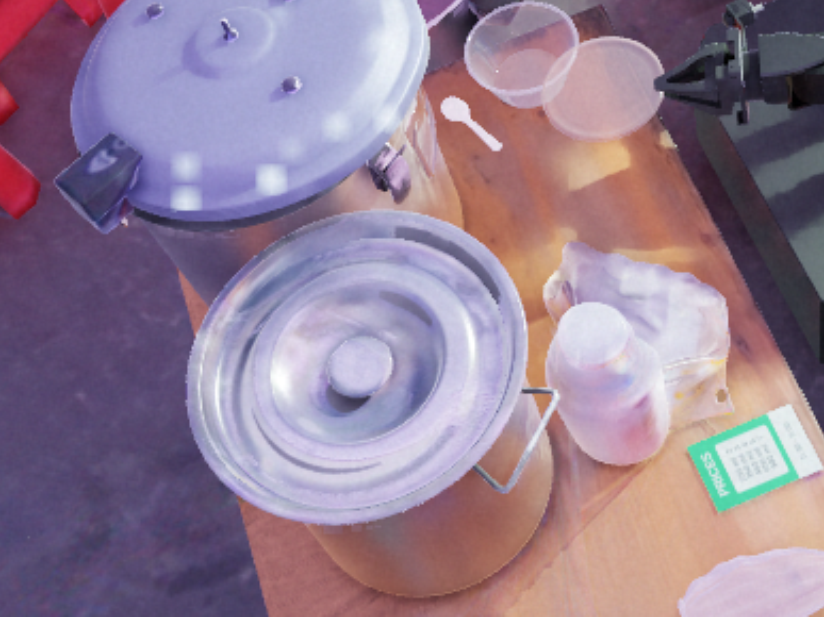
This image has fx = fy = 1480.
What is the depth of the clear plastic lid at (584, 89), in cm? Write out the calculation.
Physical size: about 13.3 cm
Edge pixels: (541, 89), (655, 89)
Size in pixels = 655 - 541 = 114 px
Depth = focal length * physical size / size in pixels = 1480 * 13.3 / 114 = 172.7 cm
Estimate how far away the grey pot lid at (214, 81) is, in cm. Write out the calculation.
Physical size: about 35.0 cm
Edge pixels: (72, 97), (427, 58)
Size in pixels = sqrt((427 - 72)^2 + (97 - 58)^2) = 357 px
Depth = focal length * physical size / size in pixels = 1480 * 35.0 / 357 = 145.1 cm
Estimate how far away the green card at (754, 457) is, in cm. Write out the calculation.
Physical size: about 11.9 cm
Edge pixels: (702, 480), (806, 435)
Size in pixels = sqrt((806 - 702)^2 + (480 - 435)^2) = 113 px
Depth = focal length * physical size / size in pixels = 1480 * 11.9 / 113 = 155.9 cm
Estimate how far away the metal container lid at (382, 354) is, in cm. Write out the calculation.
Physical size: about 31.7 cm
Edge pixels: (198, 447), (515, 288)
Size in pixels = sqrt((515 - 198)^2 + (447 - 288)^2) = 355 px
Depth = focal length * physical size / size in pixels = 1480 * 31.7 / 355 = 132.2 cm
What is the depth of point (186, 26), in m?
1.430
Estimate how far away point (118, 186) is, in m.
1.349
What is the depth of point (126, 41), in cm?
143.7
